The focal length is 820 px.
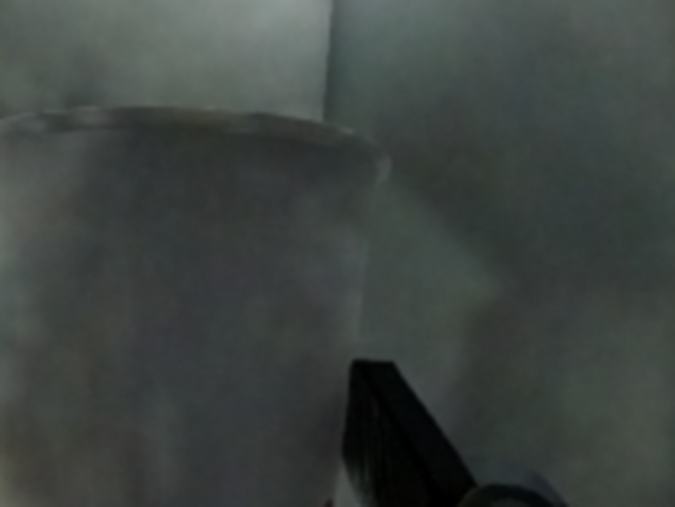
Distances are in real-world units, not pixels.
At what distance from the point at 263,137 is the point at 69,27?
0.110 m

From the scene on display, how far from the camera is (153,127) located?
0.117 metres

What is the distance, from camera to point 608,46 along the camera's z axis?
0.648 feet

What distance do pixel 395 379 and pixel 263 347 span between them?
2.3 centimetres

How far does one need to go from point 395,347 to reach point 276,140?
0.101m

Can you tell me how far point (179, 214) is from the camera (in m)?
0.120

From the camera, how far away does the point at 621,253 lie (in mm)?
180

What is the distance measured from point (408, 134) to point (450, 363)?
0.068 metres

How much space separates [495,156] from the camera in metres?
0.211

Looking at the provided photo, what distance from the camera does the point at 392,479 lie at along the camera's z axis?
0.121 metres

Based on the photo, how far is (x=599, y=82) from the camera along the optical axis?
196mm

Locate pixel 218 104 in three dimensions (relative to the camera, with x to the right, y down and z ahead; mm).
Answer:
(-35, -43, 238)

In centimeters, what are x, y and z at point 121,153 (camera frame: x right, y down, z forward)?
(-3.2, -1.5, 11.8)

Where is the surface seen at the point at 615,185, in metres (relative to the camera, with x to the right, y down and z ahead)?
(0.054, -0.014, 0.186)

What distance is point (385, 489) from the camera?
0.405 feet

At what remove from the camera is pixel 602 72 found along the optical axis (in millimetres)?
197
